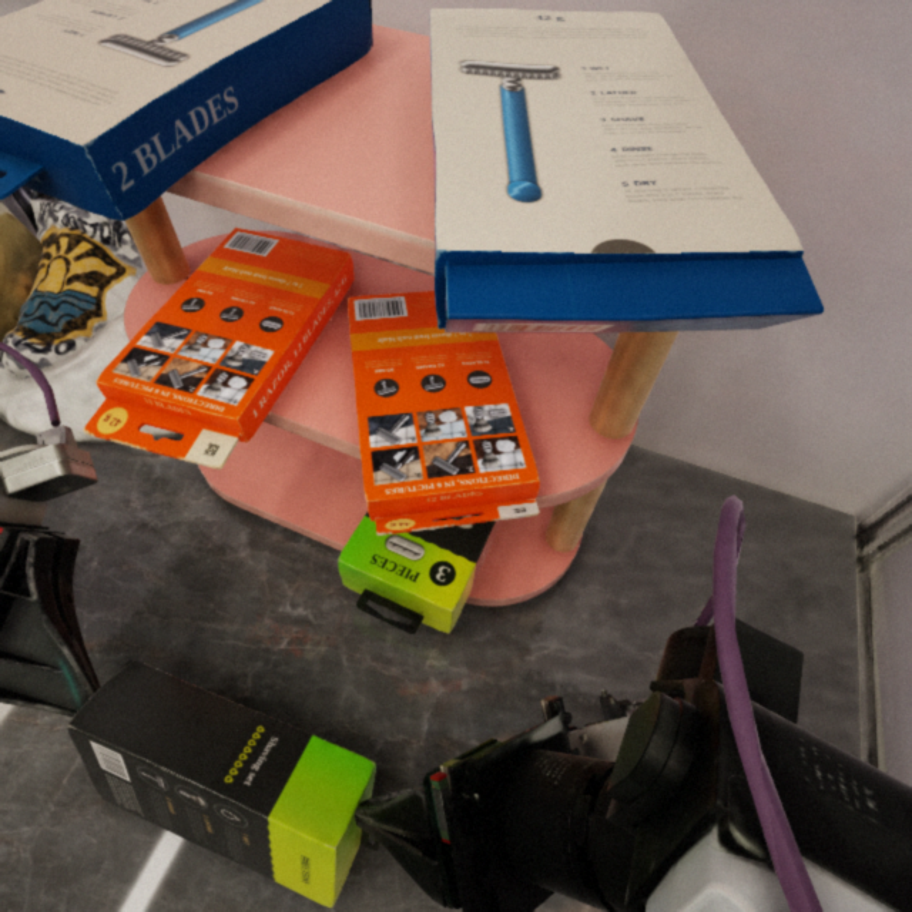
<question>I'm wondering how far the black shaving razor box near (210, 757) is from the orange shaving razor pack near (466, 438). Reply in plain English.</question>
<answer>That's roughly 24.3 centimetres.</answer>
<question>What is the true length of the black shaving razor box near (210, 757), not its size in pixels? Reply in plain English.</question>
<answer>I'd put the black shaving razor box near (210, 757) at 20.8 centimetres.</answer>
